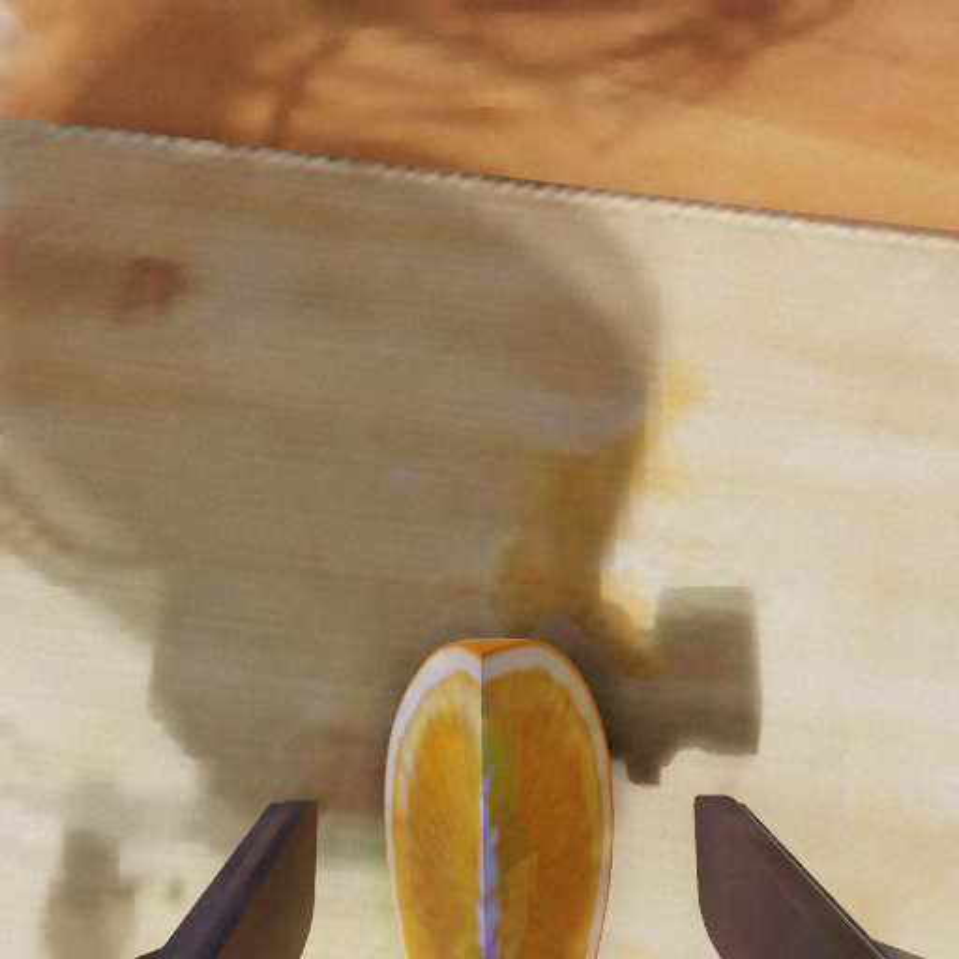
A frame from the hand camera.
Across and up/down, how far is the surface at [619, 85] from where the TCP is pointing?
That's 0.041 metres right and 0.201 metres up.
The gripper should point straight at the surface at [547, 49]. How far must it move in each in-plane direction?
0.018 metres right and 0.214 metres up, then it's aligned.
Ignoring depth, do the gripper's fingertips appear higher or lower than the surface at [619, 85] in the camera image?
In the camera image, the gripper's fingertips appear lower than the surface at [619, 85].
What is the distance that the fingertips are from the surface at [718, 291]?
I'd put it at 0.136 metres.
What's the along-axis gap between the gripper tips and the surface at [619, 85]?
0.037 metres ahead.
